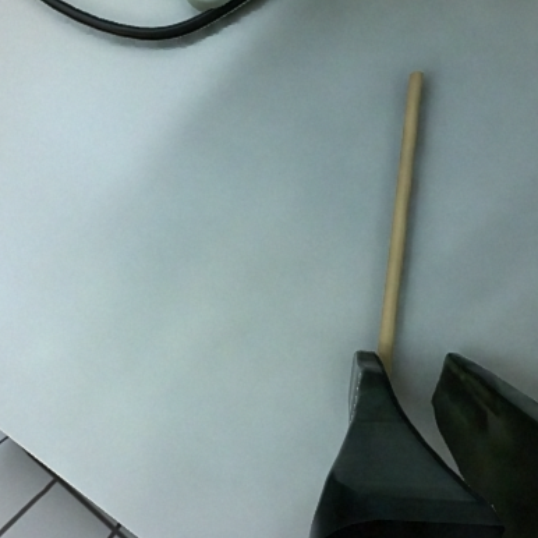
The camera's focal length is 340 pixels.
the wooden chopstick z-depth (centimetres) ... 11.9
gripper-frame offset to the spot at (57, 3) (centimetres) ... 11.4 to the left, 11.2 up, 3.9 forward
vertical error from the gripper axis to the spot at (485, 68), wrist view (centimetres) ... 9.4 up
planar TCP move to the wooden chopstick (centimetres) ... 0.4 to the left, 1.8 up
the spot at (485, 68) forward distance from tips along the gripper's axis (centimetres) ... 4.2
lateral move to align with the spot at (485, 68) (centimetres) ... 2.5 to the right
